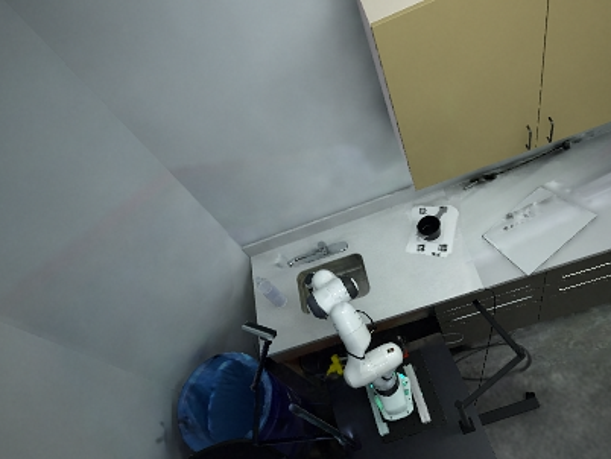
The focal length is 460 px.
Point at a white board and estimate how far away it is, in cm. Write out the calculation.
Position in the image: (540, 225)
Endpoints: (504, 256), (568, 200)
Span in pixels = √((568 − 504)² + (256 − 200)²) = 85 px
Real span ≈ 41.2 cm
Depth = focal length × real span ÷ span in pixels = 460 × 41.2 ÷ 85 = 223.0 cm
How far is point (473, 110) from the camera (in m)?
1.596
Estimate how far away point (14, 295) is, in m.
1.708
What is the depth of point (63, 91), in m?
1.582
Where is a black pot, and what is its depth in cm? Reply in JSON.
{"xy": [429, 233], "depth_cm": 237.0}
